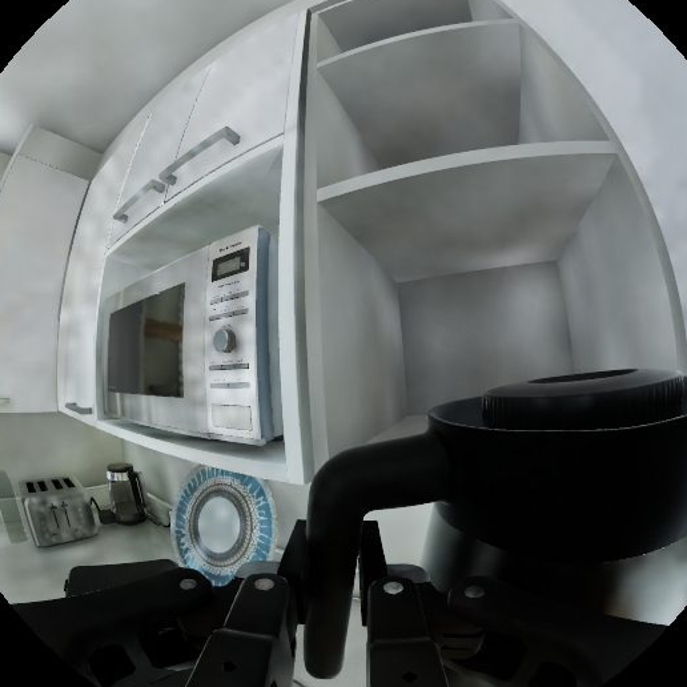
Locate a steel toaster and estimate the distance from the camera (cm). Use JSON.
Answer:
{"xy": [67, 503], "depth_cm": 62.6}

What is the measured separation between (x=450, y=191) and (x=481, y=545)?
0.334 meters

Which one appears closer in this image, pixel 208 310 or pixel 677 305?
pixel 677 305

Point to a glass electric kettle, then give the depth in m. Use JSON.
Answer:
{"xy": [127, 509], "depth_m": 0.849}

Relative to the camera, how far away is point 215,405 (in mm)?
339

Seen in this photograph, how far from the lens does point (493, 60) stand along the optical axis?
0.981 feet

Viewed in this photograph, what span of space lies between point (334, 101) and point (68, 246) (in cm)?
110.2

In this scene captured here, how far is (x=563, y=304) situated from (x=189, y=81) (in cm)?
108.5

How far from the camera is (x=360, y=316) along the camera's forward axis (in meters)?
0.401

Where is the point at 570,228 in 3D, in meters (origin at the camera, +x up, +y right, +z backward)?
(0.179, 0.358, -0.352)

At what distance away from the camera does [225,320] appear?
0.341 metres

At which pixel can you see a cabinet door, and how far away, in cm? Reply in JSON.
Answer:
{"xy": [24, 289], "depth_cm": 60.1}

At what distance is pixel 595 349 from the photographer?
34.9cm

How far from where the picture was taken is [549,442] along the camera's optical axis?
51 mm

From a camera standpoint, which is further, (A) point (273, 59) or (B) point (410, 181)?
(A) point (273, 59)

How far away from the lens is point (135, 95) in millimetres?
610

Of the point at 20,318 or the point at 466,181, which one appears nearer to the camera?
the point at 466,181

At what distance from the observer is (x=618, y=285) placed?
9.98 inches

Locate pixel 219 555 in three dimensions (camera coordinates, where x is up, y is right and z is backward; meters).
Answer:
(-0.590, -0.345, -0.635)

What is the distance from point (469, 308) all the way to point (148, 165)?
791 millimetres
